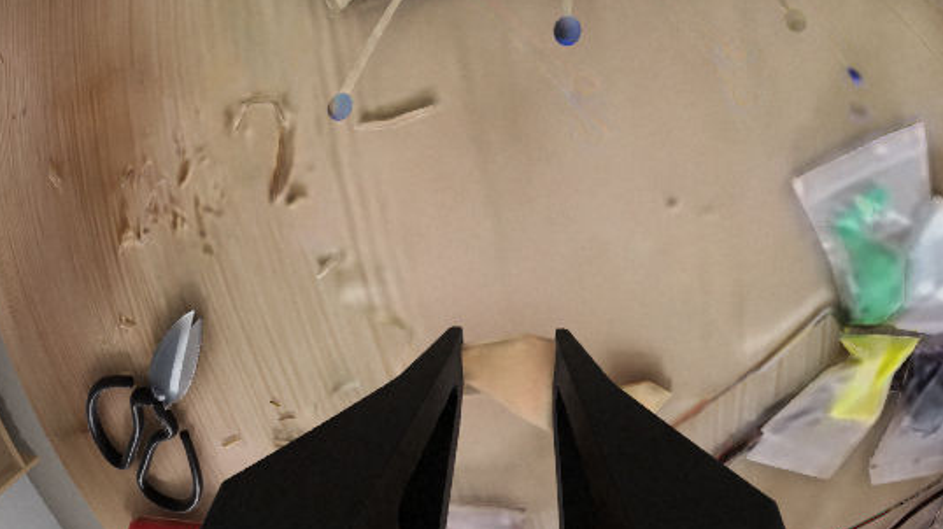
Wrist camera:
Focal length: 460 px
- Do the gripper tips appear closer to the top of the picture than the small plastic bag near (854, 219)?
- no
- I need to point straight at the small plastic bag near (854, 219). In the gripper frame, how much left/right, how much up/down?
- 125 mm to the right, then 23 mm up
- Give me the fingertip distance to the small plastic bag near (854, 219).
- roughly 132 mm
